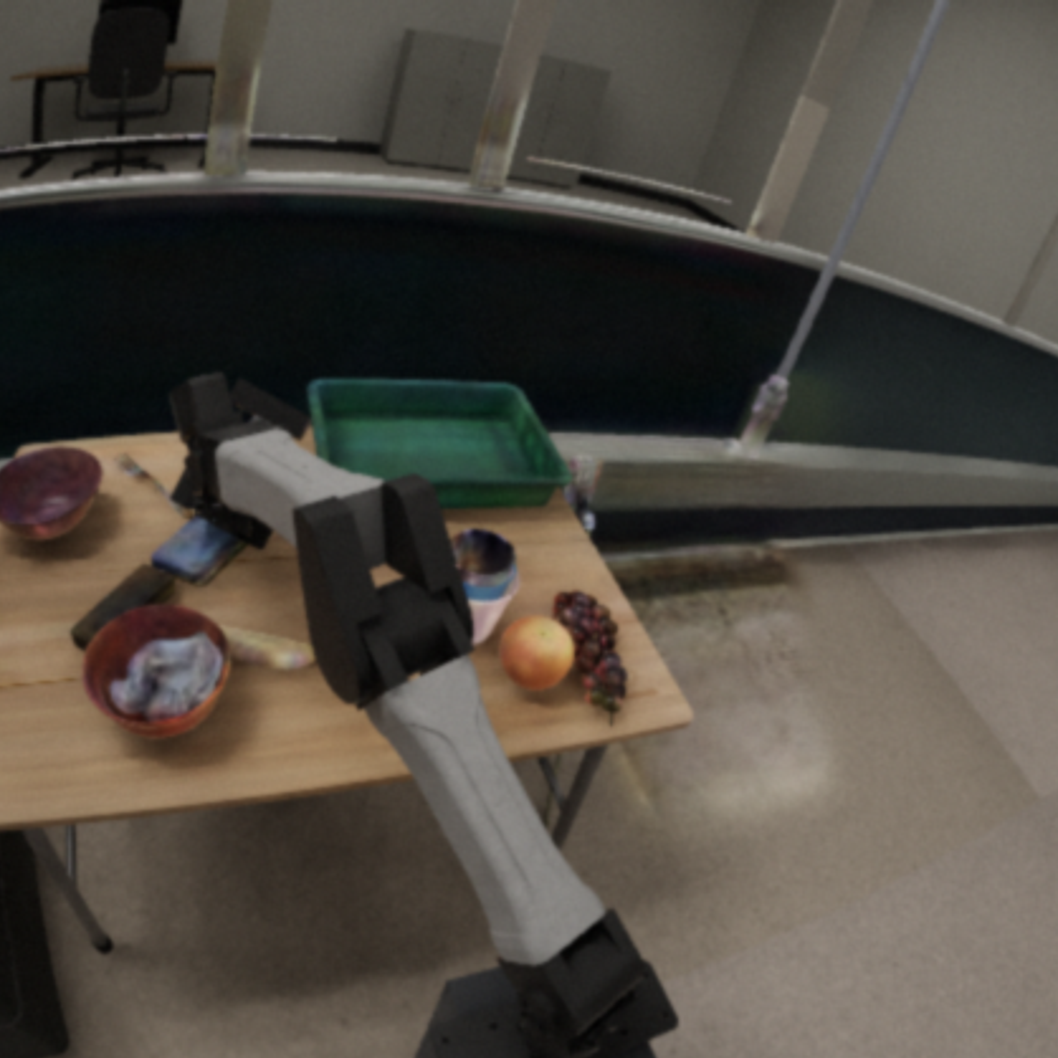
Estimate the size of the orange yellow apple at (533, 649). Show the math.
True size ~ 7.6 cm
Edge pixels: (509, 625), (561, 677)
Size in the image = sqrt((561 - 509)**2 + (677 - 625)**2) = 74 px
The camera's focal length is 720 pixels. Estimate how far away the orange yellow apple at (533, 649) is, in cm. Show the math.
Distance from the camera = focal length * true size / size in the image = 720 * 7.6 / 74 = 73.9 cm
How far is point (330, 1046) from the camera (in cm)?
80.0
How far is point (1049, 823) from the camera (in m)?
1.479
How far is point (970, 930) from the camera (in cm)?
120.1
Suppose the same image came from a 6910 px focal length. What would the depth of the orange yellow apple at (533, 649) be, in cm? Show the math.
Distance from the camera = focal length * true size / size in the image = 6910 * 7.6 / 74 = 709.7 cm
